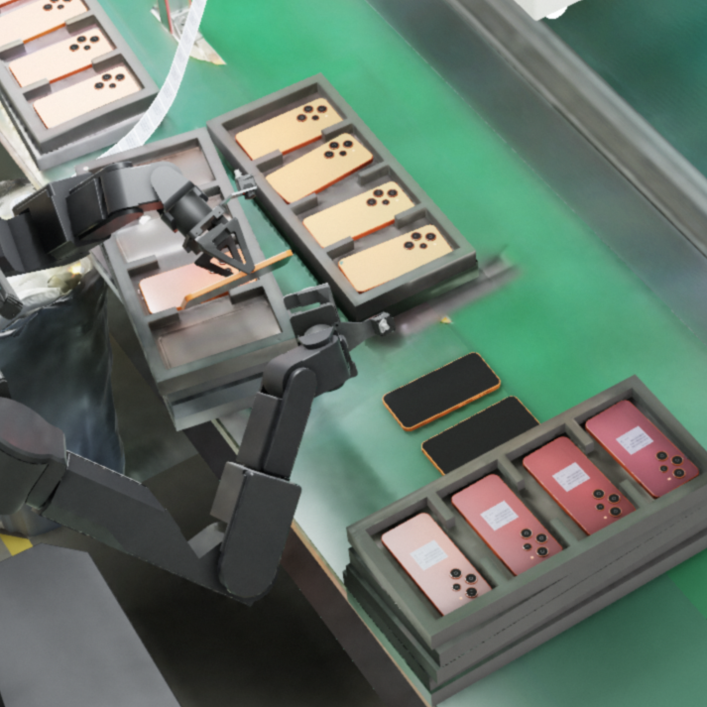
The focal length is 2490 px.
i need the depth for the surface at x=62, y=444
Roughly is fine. 11 feet
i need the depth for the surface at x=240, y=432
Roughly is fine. 12 feet
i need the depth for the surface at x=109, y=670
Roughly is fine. 13 feet
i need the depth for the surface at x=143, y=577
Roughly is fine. 15 feet
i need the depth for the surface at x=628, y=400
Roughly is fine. 12 feet
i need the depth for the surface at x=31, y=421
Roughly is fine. 11 feet
